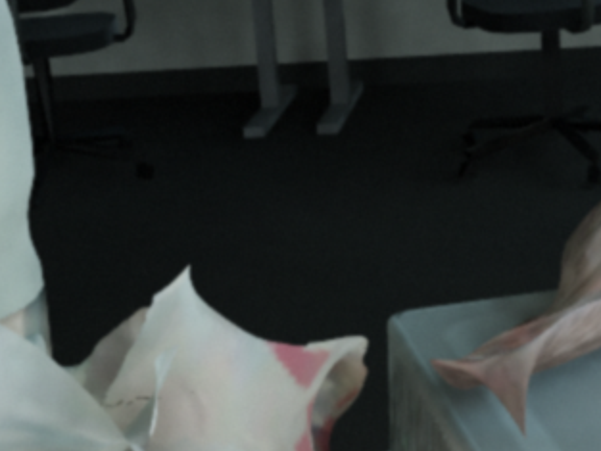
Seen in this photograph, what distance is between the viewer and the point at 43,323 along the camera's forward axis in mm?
534

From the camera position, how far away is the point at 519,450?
0.565 metres

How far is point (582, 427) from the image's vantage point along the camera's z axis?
591mm

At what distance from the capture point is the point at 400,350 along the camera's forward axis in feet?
2.235

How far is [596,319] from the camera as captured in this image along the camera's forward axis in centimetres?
59.9

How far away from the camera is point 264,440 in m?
0.529

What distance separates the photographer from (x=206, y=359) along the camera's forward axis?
518mm
